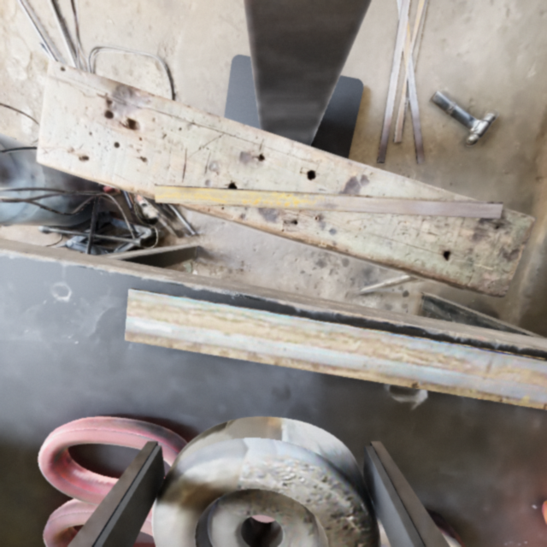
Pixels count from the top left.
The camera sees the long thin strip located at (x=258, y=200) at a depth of 42.5 centimeters.
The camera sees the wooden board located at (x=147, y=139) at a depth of 40.8 centimeters.
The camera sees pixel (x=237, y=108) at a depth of 86.5 centimeters.
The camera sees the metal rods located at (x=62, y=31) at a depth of 84.9 centimeters.
